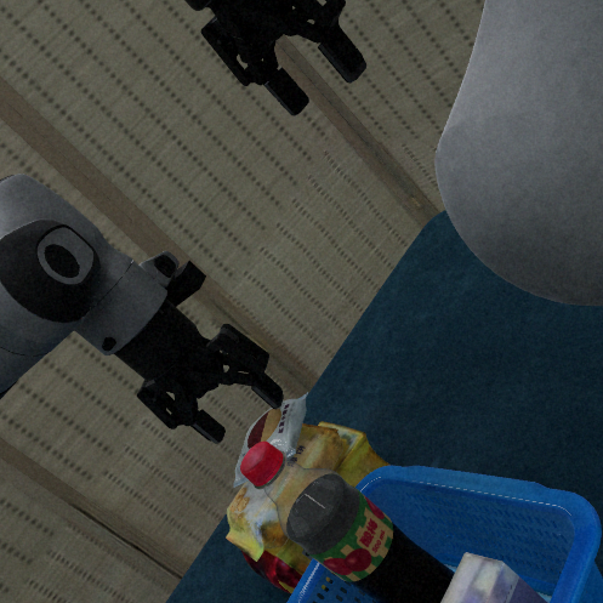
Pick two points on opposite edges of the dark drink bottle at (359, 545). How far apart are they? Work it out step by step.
Actual size ≈ 5.9 cm
Edge pixels: (336, 575), (385, 514)
Size in pixels = √((385 − 336)² + (575 − 514)²) = 78 px
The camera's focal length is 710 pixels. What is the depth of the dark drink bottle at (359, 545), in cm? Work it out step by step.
Depth = focal length × actual size ÷ size in pixels = 710 × 5.9 ÷ 78 = 53.7 cm
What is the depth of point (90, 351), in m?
1.349
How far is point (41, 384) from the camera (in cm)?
131.4
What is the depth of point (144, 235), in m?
1.379
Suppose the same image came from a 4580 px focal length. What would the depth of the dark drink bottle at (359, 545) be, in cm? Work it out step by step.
Depth = focal length × actual size ÷ size in pixels = 4580 × 5.9 ÷ 78 = 346.4 cm
